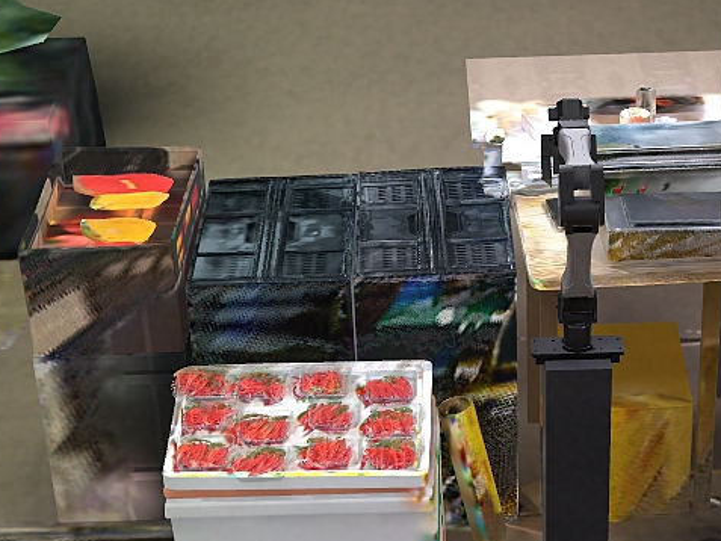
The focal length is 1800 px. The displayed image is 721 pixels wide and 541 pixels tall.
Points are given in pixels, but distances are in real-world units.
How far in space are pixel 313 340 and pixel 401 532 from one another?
1.871ft

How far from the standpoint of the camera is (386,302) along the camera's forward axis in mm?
4279

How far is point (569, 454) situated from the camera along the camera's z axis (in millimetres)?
3933

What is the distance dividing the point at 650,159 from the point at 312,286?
877mm

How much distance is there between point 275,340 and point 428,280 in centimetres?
40.6

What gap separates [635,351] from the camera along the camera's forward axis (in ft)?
15.26

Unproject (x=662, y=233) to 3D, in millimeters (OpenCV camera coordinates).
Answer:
(702, -86, 4178)

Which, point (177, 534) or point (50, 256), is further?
point (50, 256)

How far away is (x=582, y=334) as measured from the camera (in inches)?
150.97

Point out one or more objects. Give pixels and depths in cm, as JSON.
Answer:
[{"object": "yellow tube", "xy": [460, 417], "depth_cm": 431.3}]

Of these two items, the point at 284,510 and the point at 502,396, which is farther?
the point at 502,396

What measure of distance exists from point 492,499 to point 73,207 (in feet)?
4.34

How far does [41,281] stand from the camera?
4.33m

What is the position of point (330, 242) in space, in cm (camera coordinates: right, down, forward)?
(-7.5, -6.9, 447.4)

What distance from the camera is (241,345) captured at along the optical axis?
4357mm

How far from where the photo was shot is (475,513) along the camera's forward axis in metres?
4.44

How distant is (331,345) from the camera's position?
14.271 feet
